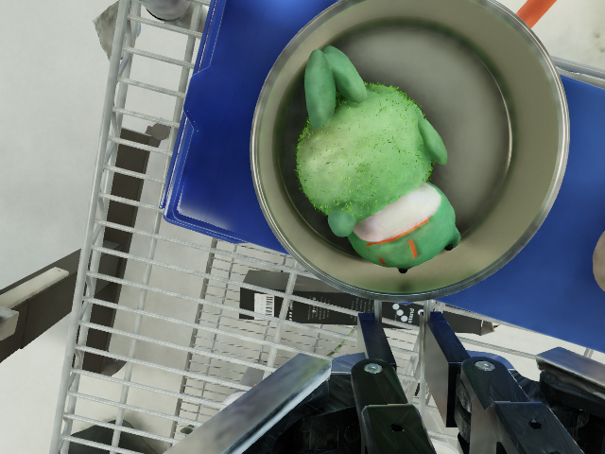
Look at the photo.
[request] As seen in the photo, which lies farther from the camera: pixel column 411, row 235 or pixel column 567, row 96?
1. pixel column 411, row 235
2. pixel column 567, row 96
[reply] 2
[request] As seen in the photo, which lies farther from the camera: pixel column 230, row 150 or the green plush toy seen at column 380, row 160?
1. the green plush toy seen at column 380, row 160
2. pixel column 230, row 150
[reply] 2
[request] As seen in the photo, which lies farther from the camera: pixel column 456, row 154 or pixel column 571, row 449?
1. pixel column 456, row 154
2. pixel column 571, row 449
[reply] 1
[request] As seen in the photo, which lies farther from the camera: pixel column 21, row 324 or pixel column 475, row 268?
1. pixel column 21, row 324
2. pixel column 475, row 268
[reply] 1
